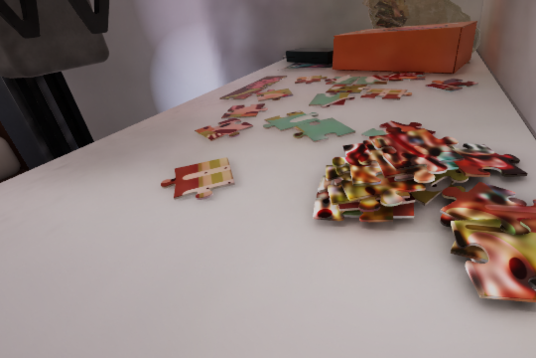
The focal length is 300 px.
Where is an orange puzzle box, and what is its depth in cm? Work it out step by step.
Position in the image: (354, 52)
Edge pixels: (332, 57), (472, 46)
Apparent size = sqrt((472 - 332)^2 + (57 - 46)^2) = 140 px
Physical size ≈ 23.8 cm
Depth = focal length * physical size / apparent size = 300 * 23.8 / 140 = 51.0 cm
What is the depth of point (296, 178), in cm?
23.4
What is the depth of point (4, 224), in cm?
21.9
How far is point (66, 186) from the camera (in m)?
0.263
